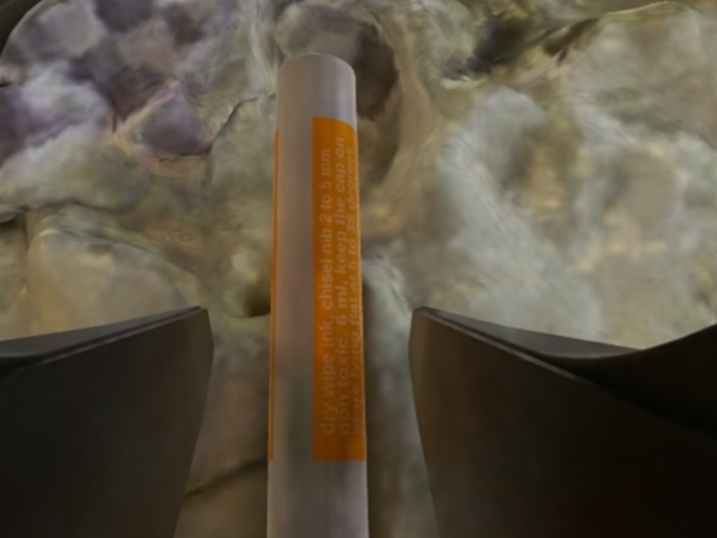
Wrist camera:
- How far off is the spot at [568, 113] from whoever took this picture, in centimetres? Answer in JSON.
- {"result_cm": 17.1}
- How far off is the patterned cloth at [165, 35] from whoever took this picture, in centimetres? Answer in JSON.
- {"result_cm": 17.5}
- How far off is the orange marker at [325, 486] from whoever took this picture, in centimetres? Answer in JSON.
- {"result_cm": 10.6}
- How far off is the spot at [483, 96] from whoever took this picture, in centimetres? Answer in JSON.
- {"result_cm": 16.5}
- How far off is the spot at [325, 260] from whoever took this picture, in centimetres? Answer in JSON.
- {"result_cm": 11.7}
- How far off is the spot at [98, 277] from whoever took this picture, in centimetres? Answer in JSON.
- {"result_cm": 13.6}
